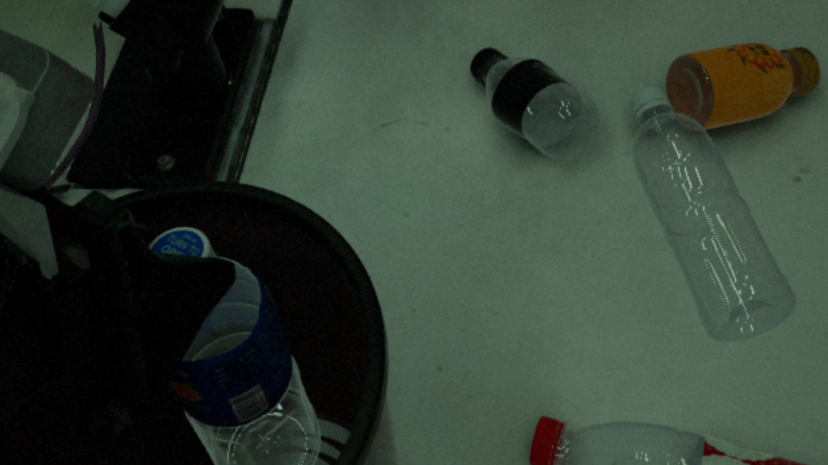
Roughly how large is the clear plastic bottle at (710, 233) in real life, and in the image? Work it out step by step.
Physical size ≈ 19.8 cm
Endpoints: (645, 103), (760, 333)
Apparent size = √((760 − 645)² + (333 − 103)²) = 257 px
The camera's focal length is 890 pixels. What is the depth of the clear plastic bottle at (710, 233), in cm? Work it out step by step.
Distance from the camera = focal length × physical size ÷ apparent size = 890 × 19.8 ÷ 257 = 68.6 cm
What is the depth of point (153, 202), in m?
0.442
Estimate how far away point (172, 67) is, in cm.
71.7
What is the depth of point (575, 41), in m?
0.831
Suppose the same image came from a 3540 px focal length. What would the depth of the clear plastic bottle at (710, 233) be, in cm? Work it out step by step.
Distance from the camera = focal length × physical size ÷ apparent size = 3540 × 19.8 ÷ 257 = 272.7 cm
